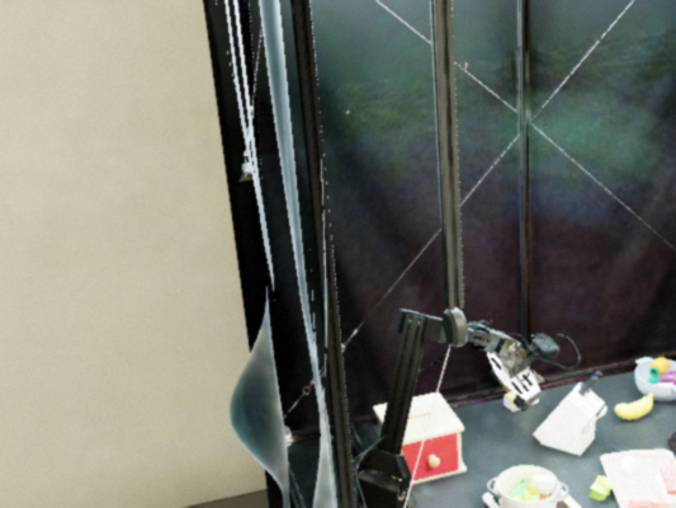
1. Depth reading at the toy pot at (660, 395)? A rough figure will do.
2.4 metres.
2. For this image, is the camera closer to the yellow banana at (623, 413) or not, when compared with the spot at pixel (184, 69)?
Yes.
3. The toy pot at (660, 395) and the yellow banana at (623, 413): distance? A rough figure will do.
0.1 metres.
